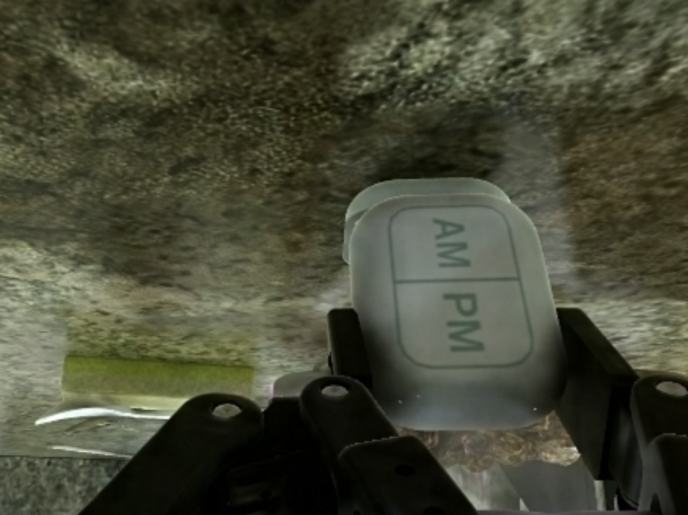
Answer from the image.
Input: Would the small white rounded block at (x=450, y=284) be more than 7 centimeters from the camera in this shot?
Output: yes
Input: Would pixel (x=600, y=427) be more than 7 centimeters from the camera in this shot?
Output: yes
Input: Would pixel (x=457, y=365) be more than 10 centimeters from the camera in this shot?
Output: yes
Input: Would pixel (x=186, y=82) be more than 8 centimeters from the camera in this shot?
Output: yes
